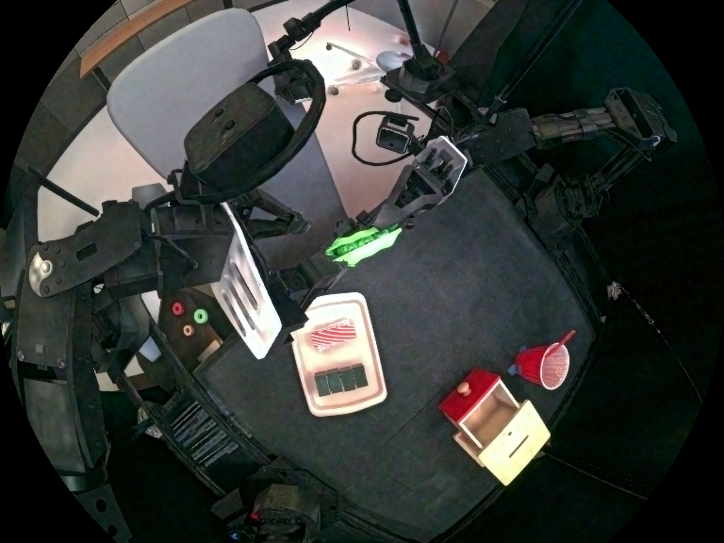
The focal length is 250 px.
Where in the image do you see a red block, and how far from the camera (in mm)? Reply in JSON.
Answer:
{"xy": [337, 336], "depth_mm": 421}

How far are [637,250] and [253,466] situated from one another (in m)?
1.155

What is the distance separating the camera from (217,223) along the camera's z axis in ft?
0.400

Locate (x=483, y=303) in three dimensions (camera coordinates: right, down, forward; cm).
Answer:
(26.7, 6.9, 50.8)

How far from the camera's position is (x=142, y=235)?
10.1 cm

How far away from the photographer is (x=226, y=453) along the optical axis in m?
0.379

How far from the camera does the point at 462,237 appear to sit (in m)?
0.529

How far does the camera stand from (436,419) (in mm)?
449

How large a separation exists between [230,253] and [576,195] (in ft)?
2.231

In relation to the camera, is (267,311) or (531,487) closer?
(267,311)

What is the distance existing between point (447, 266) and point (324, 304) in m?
0.264

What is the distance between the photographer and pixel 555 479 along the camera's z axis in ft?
1.051

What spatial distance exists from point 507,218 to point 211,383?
777 mm

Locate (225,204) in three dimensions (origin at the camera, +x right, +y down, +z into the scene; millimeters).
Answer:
(-88, -43, 142)

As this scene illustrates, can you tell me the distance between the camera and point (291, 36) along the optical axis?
0.353m

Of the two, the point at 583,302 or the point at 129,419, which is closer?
the point at 129,419

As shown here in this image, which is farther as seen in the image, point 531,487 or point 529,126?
point 531,487

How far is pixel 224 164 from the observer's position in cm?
8.6
